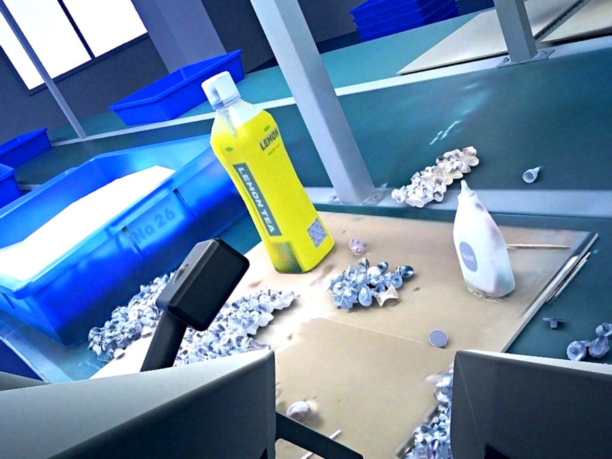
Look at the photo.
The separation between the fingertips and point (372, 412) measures 35.0 cm.
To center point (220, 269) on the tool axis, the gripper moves 4.8 cm left and 3.9 cm down.
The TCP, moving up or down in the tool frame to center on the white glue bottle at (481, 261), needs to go 8.5 cm down.
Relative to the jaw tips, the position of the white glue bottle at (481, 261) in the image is higher.
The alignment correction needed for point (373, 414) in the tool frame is 4.0 cm right and 17.5 cm down.
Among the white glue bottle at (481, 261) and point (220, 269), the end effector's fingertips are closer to point (220, 269).
